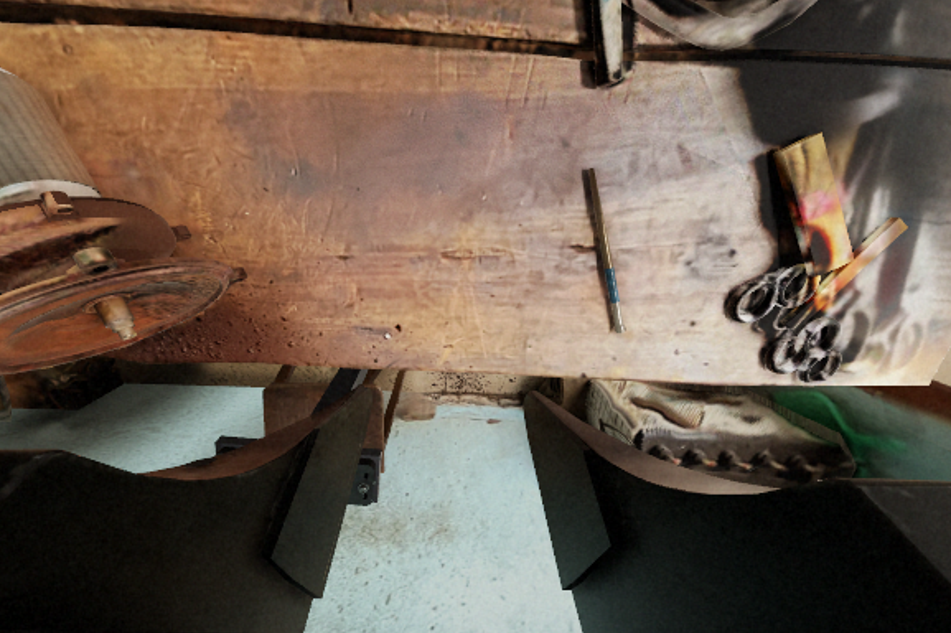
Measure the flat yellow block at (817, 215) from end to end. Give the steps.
True size ~ 14.3 cm
Edge pixels: (796, 141), (833, 270)
Size in the image = sqrt((833 - 796)**2 + (270 - 141)**2) = 134 px
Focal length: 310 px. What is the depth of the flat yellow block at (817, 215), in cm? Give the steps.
Distance = focal length * true size / size in the image = 310 * 14.3 / 134 = 33.1 cm
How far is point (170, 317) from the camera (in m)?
0.328
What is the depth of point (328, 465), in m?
0.094
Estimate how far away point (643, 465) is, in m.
0.070
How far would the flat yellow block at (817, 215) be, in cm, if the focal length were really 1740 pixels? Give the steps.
Distance = focal length * true size / size in the image = 1740 * 14.3 / 134 = 185.7 cm
